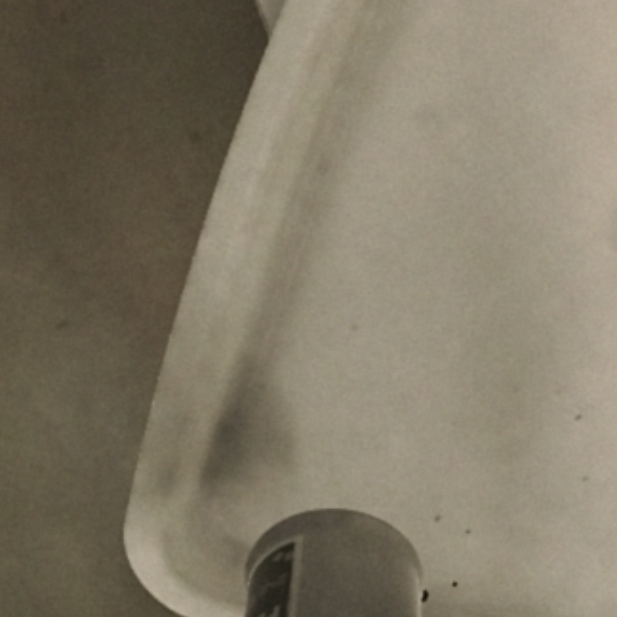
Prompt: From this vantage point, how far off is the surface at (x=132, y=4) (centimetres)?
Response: About 83.7 cm

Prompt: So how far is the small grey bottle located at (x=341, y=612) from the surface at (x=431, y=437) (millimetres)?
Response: About 89 mm

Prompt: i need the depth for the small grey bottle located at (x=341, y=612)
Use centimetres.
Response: About 9.9 cm

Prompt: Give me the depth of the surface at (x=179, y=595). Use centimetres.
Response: About 17.2 cm

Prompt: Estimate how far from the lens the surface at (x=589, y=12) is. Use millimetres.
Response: About 145 mm

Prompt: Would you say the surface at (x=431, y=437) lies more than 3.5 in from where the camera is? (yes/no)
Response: Yes

